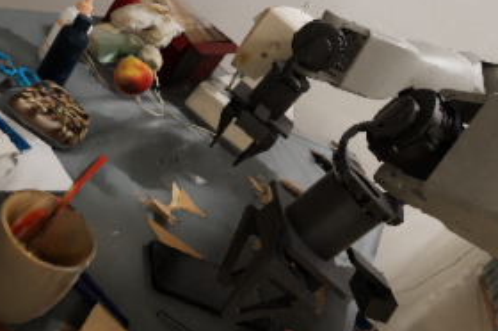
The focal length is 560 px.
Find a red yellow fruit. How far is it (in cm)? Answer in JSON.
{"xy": [134, 72], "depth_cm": 100.1}
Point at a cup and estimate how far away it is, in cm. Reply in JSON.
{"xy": [34, 282], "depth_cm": 44.0}
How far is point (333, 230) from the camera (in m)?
0.446
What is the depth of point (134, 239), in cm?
68.2
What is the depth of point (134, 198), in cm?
75.9
